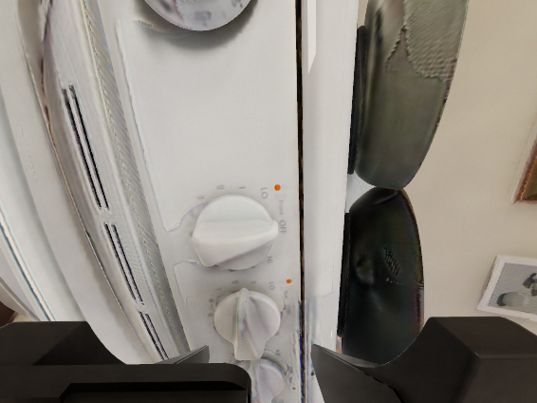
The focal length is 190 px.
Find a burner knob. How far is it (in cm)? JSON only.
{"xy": [226, 239], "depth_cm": 10.2}
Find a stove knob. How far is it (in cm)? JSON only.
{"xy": [245, 331], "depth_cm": 12.2}
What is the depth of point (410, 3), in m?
0.12
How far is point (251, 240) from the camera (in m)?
0.10
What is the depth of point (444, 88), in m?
0.12
